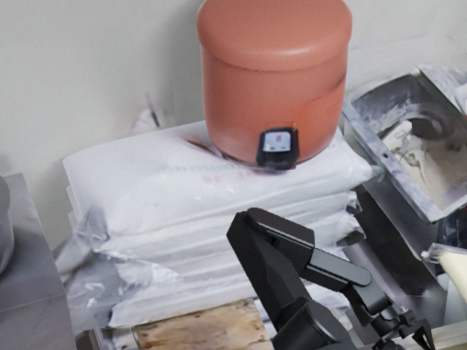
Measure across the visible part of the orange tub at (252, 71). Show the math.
Real size ≈ 39.2 cm
Edges: (202, 83), (345, 83)
Size in pixels = 345 − 202 = 143 px
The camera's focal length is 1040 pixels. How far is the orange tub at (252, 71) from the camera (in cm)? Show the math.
Distance from the camera = focal length × real size / size in pixels = 1040 × 39.2 / 143 = 285.1 cm
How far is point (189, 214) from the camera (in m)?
2.81
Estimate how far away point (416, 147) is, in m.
3.33
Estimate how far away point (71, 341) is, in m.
2.79
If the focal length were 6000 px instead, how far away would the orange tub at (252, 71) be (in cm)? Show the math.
Distance from the camera = focal length × real size / size in pixels = 6000 × 39.2 / 143 = 1644.8 cm
